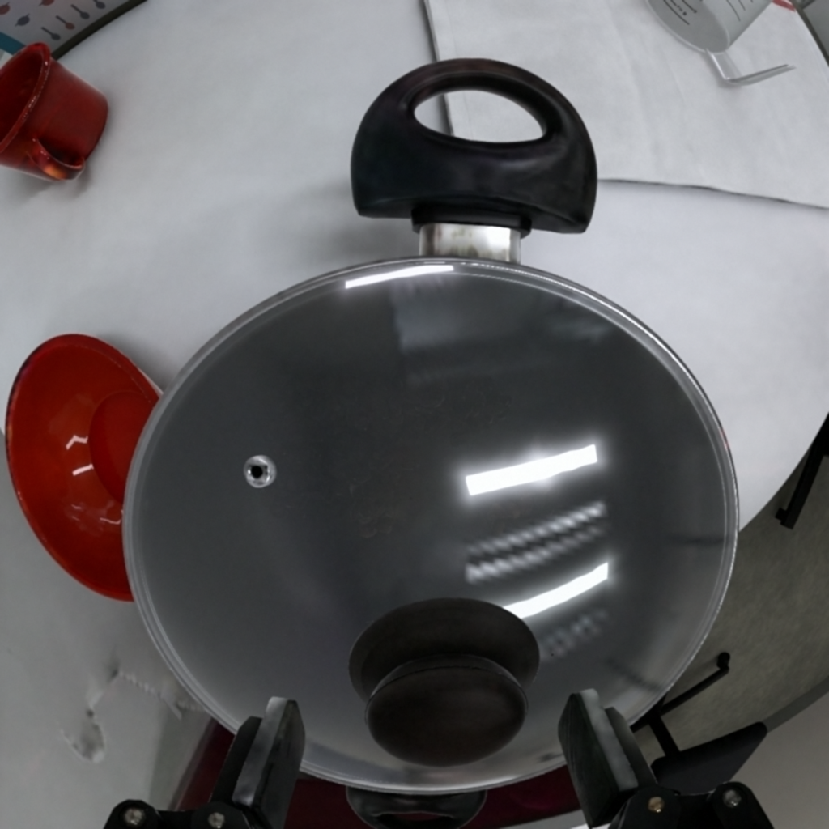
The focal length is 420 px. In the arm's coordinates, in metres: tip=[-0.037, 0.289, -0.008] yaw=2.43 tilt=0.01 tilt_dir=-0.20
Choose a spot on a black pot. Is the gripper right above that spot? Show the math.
Black pot: pixel (444, 168)
Spot straight below the gripper: (431, 675)
Gap right in the picture ≈ 0.003 m
Gap up in the picture ≈ 0.152 m
Picture right, in the arm's axes = (cos(yaw), sin(yaw)) = (cos(2.43), sin(2.43)) = (-0.757, 0.653)
Picture up, in the arm's axes = (-sin(yaw), cos(yaw)) = (-0.653, -0.757)
Move = gap right × picture right + gap up × picture up = 0.003 × (-0.757, 0.653) + 0.152 × (-0.653, -0.757) = (-0.102, -0.113) m
New position = tip + move = (-0.037, 0.289) + (-0.102, -0.113) = (-0.139, 0.176) m
Length of the move = √((-0.102)² + (-0.113)²) = 0.152 m
Lined up (within 0.02 m)? 0.152 ≥ 0.02, so no
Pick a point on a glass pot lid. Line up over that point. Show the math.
Glass pot lid: pixel (545, 444)
Spot straight below the gripper: (431, 675)
Gap right in the picture ≈ 0.029 m
Gap up in the picture ≈ 0.074 m
Picture right, in the arm's axes = (cos(yaw), sin(yaw)) = (cos(2.43), sin(2.43)) = (-0.757, 0.653)
Picture up, in the arm's axes = (-sin(yaw), cos(yaw)) = (-0.653, -0.757)
Move = gap right × picture right + gap up × picture up = 0.029 × (-0.757, 0.653) + 0.074 × (-0.653, -0.757) = (-0.070, -0.037) m
New position = tip + move = (-0.037, 0.289) + (-0.070, -0.037) = (-0.107, 0.252) m
Length of the move = √((-0.070)² + (-0.037)²) = 0.079 m
Lined up before moving (within 0.02 m)? 0.079 ≥ 0.02, so no
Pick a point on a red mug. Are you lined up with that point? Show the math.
Red mug: pixel (48, 134)
Spot straight below the gripper: (431, 675)
Gap right in the picture ≈ -0.240 m
Gap up in the picture ≈ 0.248 m
Picture right, in the arm's axes = (cos(yaw), sin(yaw)) = (cos(2.43), sin(2.43)) = (-0.757, 0.653)
Picture up, in the arm's axes = (-sin(yaw), cos(yaw)) = (-0.653, -0.757)
Move = gap right × picture right + gap up × picture up = -0.240 × (-0.757, 0.653) + 0.248 × (-0.653, -0.757) = (0.020, -0.344) m
New position = tip + move = (-0.037, 0.289) + (0.020, -0.344) = (-0.017, -0.055) m
Length of the move = √(0.020² + (-0.344)²) = 0.345 m
Lined up (within 0.02 m)? 0.345 ≥ 0.02, so no
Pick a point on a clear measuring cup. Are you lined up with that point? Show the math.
Clear measuring cup: pixel (683, 25)
Spot straight below the gripper: (431, 675)
Gap right in the picture ≈ 0.184 m
Gap up in the picture ≈ 0.344 m
Picture right, in the arm's axes = (cos(yaw), sin(yaw)) = (cos(2.43), sin(2.43)) = (-0.757, 0.653)
Picture up, in the arm's axes = (-sin(yaw), cos(yaw)) = (-0.653, -0.757)
Move = gap right × picture right + gap up × picture up = 0.184 × (-0.757, 0.653) + 0.344 × (-0.653, -0.757) = (-0.364, -0.140) m
New position = tip + move = (-0.037, 0.289) + (-0.364, -0.140) = (-0.401, 0.149) m
Length of the move = √((-0.364)² + (-0.140)²) = 0.390 m
Lined up (within 0.02 m)? 0.390 ≥ 0.02, so no
